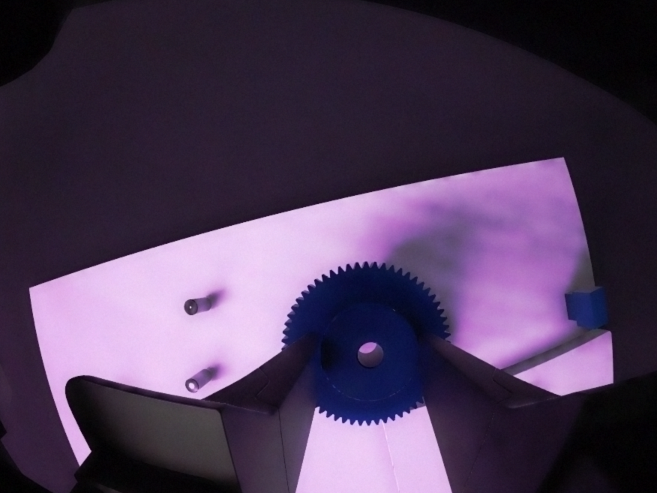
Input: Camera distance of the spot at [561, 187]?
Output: About 165 mm.
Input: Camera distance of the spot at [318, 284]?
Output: About 116 mm.
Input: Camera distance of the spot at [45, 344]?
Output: About 169 mm.
